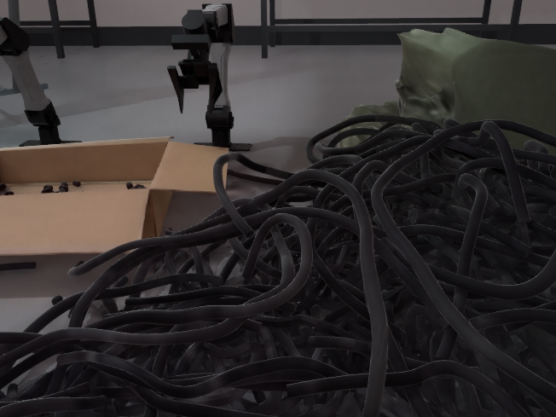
Q: Which one is more in the foreground, the spot at pixel column 175, row 166 or the spot at pixel column 319, row 287?
A: The closer one is the spot at pixel column 319, row 287.
Q: How much distance separates the camera from the spot at pixel column 437, row 234?
A: That's 70.3 cm.
Q: distance camera the spot at pixel column 121, row 391
A: About 66.3 cm.
